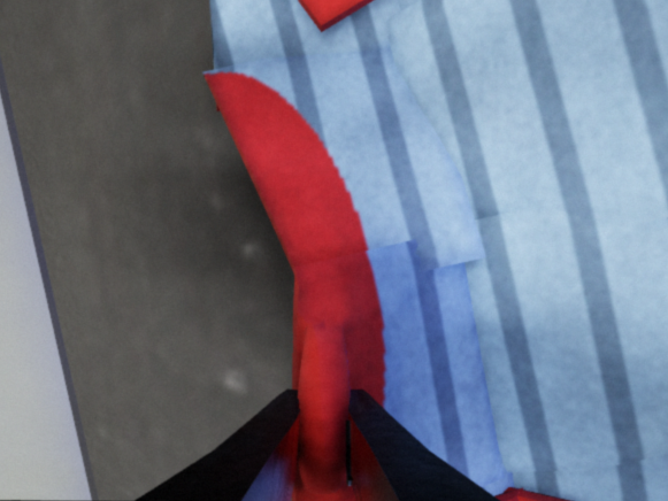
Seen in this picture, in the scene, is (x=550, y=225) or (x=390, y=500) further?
(x=550, y=225)

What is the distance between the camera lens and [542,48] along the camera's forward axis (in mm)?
155

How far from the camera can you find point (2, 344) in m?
0.36

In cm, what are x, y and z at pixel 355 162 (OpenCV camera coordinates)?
(0.7, -3.0, 17.3)

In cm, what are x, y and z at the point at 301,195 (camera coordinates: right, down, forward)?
(-1.1, -1.8, 17.0)

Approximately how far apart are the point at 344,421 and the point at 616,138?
11.1 cm

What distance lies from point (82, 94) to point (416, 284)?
257 millimetres

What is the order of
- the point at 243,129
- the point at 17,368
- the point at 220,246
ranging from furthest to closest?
the point at 17,368 → the point at 220,246 → the point at 243,129

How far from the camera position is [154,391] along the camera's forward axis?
0.33m

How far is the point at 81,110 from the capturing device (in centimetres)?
31.4

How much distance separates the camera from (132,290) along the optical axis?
12.71 inches

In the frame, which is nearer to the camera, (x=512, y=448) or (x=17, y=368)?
(x=512, y=448)

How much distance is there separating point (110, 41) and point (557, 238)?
257 millimetres

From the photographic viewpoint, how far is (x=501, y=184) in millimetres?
165

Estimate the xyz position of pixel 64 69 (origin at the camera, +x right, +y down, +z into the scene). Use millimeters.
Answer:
(-166, -112, 315)

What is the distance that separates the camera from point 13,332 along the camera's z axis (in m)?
0.37

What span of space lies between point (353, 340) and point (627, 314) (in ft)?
0.28

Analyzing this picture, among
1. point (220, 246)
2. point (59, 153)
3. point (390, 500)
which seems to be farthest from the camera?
point (59, 153)

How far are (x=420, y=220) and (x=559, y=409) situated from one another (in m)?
0.08

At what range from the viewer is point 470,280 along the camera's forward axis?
170 mm

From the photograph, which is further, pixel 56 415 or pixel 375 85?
pixel 56 415

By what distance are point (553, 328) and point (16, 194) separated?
0.37 metres

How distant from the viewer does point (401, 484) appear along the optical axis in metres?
0.08
